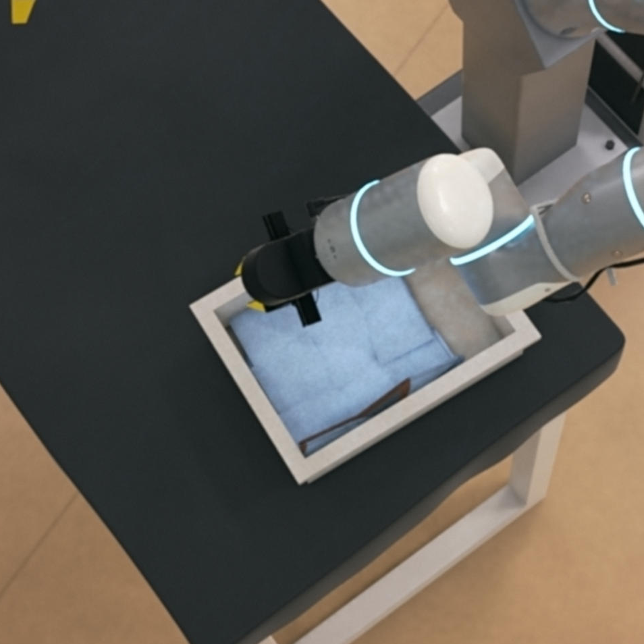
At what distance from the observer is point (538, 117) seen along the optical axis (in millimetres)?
2336

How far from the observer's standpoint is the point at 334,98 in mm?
1964

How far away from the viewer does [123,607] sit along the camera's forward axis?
2491 millimetres

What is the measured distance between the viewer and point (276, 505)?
1754mm

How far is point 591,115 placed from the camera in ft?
8.440

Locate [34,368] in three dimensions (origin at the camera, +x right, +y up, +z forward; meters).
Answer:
(-0.383, -0.062, 1.851)

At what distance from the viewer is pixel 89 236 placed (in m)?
1.917

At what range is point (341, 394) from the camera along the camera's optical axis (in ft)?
5.852

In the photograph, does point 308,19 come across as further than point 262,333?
Yes

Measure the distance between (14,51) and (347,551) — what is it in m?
0.893

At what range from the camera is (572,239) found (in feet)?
4.707

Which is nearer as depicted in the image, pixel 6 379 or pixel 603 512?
pixel 6 379

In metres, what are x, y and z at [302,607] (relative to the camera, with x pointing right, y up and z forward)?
(-0.025, -0.361, 1.763)

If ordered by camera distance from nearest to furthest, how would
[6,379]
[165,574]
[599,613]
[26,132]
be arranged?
[165,574], [6,379], [26,132], [599,613]

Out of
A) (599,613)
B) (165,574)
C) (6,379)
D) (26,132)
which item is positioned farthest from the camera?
(599,613)

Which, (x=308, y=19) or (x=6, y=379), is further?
(x=308, y=19)

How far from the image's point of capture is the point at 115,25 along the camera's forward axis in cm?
204.1

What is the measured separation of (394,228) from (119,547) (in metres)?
1.323

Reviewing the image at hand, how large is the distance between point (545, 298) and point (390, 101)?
0.481 meters

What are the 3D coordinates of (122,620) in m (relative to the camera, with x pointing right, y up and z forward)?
(-0.356, -0.532, 2.483)

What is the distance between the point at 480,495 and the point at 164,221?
0.902m

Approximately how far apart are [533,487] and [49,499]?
2.930 feet

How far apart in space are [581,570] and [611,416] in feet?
0.954
